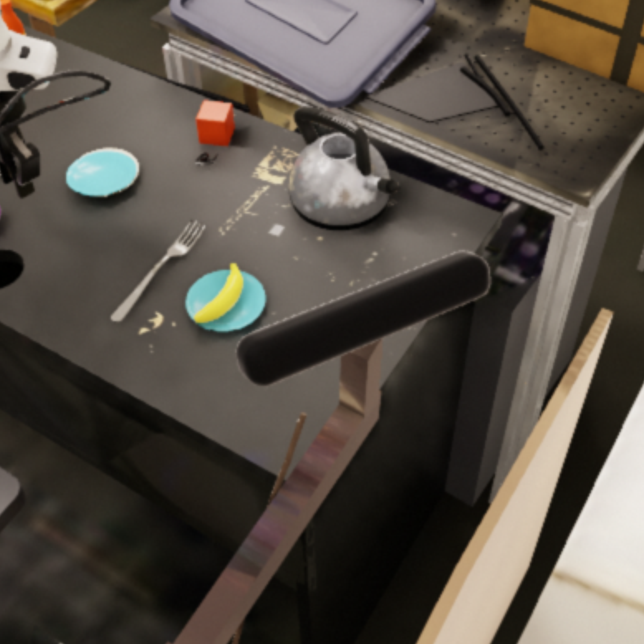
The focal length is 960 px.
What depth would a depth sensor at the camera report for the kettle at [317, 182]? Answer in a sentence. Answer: It's 1.25 m away.
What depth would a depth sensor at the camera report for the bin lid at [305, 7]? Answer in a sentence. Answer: It's 1.41 m away.
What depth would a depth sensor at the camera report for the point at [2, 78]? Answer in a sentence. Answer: It's 1.06 m away.
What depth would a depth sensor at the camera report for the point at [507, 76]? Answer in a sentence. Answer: It's 1.36 m away.
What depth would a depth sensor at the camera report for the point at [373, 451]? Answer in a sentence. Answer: It's 1.27 m away.
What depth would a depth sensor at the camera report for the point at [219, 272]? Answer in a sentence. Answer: It's 1.23 m away.
